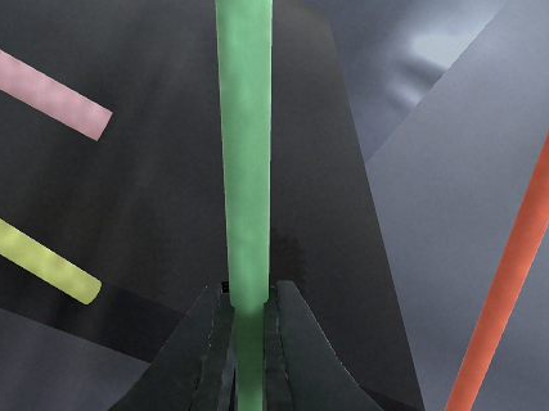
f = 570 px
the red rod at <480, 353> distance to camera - 5.4 inches
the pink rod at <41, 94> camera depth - 3.8 inches
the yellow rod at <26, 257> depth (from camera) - 4.6 inches
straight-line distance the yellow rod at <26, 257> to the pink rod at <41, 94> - 1.5 inches
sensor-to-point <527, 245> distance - 4.6 inches
